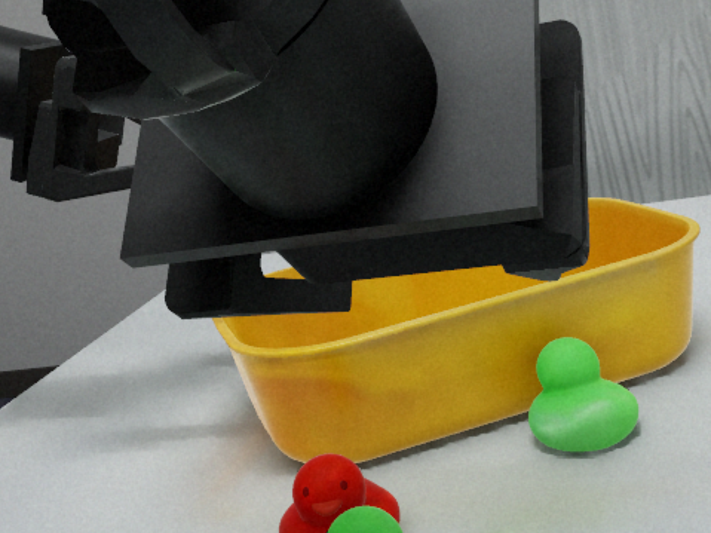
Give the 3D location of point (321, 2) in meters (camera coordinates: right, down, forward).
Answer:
(-0.006, -0.047, 0.191)

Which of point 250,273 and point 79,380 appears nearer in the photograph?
point 250,273

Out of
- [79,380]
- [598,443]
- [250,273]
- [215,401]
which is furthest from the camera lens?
[79,380]

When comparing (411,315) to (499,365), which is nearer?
(499,365)

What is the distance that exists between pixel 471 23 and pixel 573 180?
4.4 centimetres

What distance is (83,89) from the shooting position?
190 millimetres

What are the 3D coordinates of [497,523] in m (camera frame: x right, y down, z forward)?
(0.056, 0.101, 0.422)

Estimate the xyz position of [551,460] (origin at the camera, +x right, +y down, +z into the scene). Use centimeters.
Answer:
(8.5, 8.4, 46.4)

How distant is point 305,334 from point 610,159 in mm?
407

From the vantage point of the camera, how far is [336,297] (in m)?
0.339

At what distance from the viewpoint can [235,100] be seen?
20.2cm

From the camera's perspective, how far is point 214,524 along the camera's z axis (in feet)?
1.549

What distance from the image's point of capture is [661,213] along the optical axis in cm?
56.8

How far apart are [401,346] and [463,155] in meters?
0.249

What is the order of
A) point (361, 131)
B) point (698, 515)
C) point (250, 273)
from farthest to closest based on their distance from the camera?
point (698, 515)
point (250, 273)
point (361, 131)

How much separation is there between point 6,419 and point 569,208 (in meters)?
0.514

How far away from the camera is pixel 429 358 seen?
1.585ft

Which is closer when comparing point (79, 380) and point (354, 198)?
point (354, 198)

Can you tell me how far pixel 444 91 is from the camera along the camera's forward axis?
245 mm

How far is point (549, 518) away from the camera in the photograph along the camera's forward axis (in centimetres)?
41.7

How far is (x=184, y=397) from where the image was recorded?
0.641 metres

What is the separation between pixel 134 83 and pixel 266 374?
31.5 centimetres
